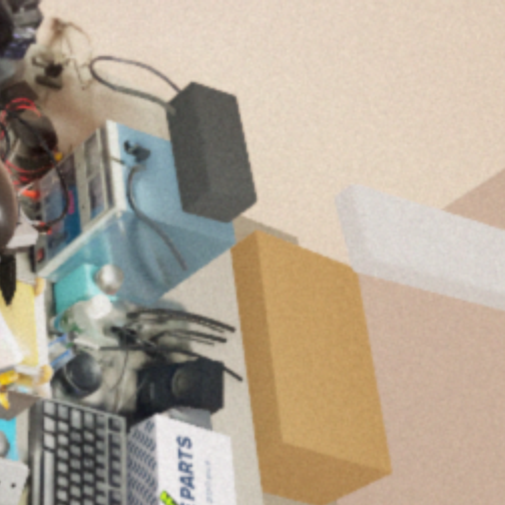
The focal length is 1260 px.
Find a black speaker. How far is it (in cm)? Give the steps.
Location: (151, 397)
Edges: (136, 392), (224, 384)
Span in the image = √((224 - 136)² + (392 - 384)²) = 88 px
Actual span ≈ 12.6 cm
Depth = focal length × actual span / span in the image = 1260 × 12.6 / 88 = 180.4 cm
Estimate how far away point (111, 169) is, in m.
1.68
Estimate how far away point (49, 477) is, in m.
1.61
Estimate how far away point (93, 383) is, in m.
1.70
